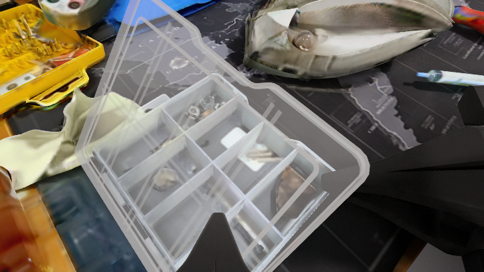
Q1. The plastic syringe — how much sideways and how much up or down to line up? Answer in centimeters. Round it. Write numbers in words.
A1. Twenty-one centimetres to the right and two centimetres up.

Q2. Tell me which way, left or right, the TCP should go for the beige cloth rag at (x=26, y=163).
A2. Left.

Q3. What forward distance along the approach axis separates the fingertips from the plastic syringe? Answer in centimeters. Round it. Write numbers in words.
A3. Fifteen centimetres.

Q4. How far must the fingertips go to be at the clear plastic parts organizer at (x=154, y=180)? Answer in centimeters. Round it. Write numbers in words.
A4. Four centimetres.

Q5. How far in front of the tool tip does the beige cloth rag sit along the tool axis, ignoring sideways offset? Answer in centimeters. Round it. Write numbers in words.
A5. Seven centimetres.

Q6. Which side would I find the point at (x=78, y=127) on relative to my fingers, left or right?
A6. Left.

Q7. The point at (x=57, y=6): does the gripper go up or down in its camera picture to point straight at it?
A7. Up.

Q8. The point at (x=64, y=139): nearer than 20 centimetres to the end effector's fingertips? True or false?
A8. True.

